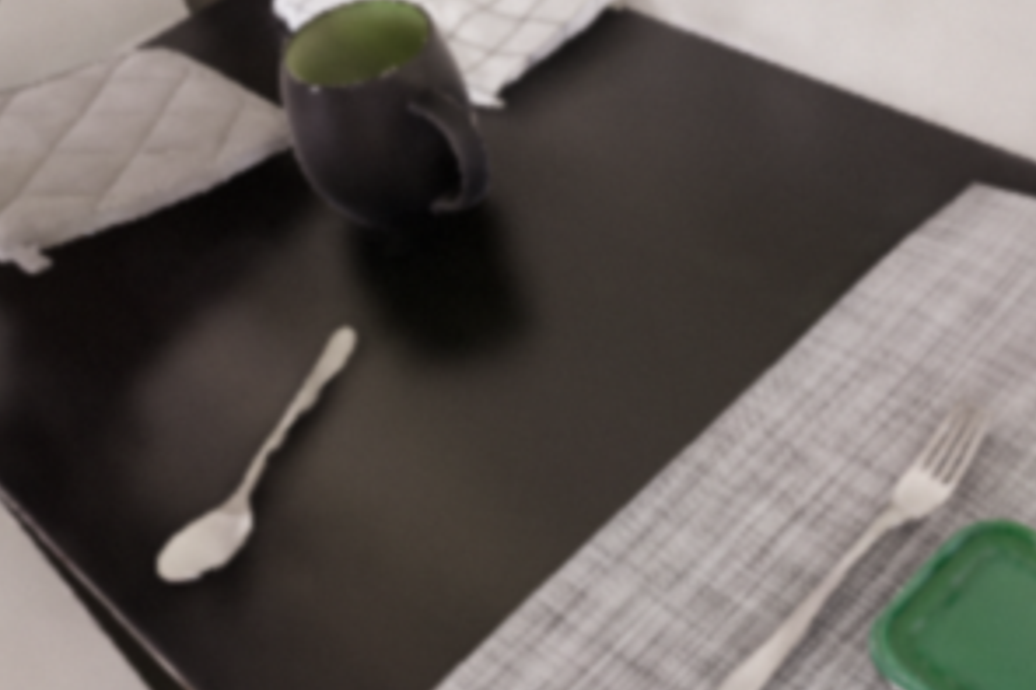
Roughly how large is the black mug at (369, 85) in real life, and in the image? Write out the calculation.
True size ≈ 13.3 cm
Edges: (342, 3), (416, 225)
Size in the image = √((416 − 342)² + (225 − 3)²) = 234 px
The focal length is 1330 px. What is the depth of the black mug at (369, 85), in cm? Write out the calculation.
Depth = focal length × true size / size in the image = 1330 × 13.3 / 234 = 75.6 cm
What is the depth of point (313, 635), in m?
0.586
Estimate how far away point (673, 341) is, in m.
0.682
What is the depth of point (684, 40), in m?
0.878
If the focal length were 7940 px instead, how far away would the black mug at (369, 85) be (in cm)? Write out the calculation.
Depth = focal length × true size / size in the image = 7940 × 13.3 / 234 = 451.3 cm
